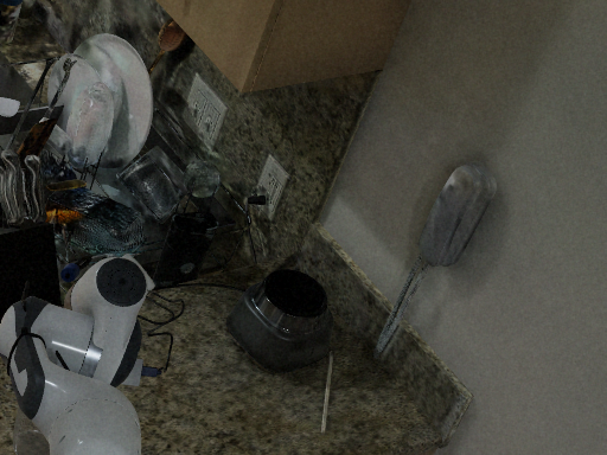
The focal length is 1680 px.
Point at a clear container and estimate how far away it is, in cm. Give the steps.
Position in the image: (153, 186)
Edge pixels: (136, 160), (177, 204)
Size in the image = sqrt((177 - 136)^2 + (204 - 160)^2) = 60 px
Real size ≈ 11.7 cm
Depth = focal length * real size / size in the image = 1680 * 11.7 / 60 = 327.6 cm
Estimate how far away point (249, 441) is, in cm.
286.2
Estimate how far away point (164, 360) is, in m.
2.946
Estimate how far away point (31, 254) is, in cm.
294.9
